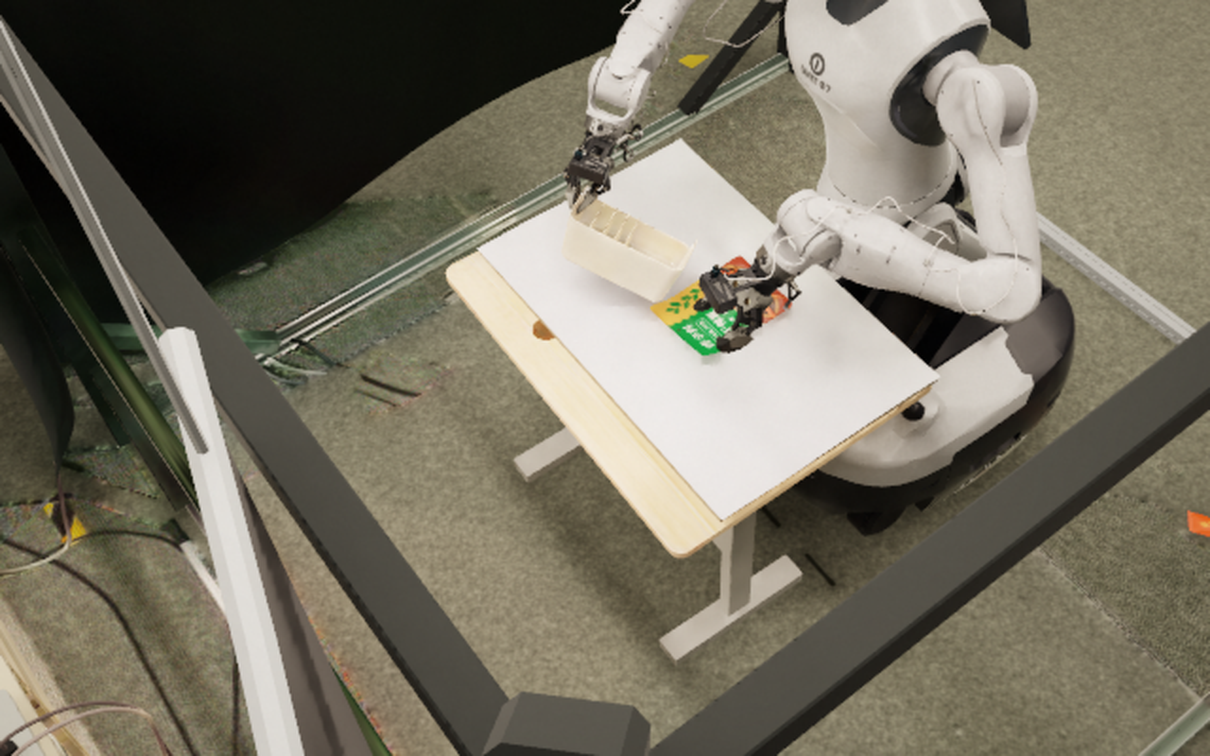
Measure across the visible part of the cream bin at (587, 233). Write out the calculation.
True span ~ 22.3 cm
Edge pixels: (569, 218), (679, 273)
Span in pixels = sqrt((679 - 569)**2 + (273 - 218)**2) = 123 px
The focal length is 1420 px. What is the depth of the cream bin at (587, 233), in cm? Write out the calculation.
Depth = focal length * true span / span in pixels = 1420 * 22.3 / 123 = 257.4 cm
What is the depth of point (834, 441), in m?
2.527
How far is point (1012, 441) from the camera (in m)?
3.089
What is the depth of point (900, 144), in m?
2.365
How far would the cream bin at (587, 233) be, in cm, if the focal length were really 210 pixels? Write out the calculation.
Depth = focal length * true span / span in pixels = 210 * 22.3 / 123 = 38.1 cm
